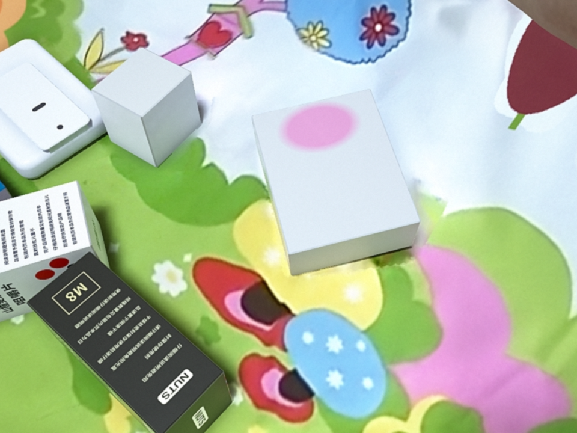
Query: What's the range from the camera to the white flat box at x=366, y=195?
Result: Roughly 292 millimeters.
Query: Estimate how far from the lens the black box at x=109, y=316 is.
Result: Close to 254 millimeters.
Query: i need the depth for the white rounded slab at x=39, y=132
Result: 335 millimeters from the camera.
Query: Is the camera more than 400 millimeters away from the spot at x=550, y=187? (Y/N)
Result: N
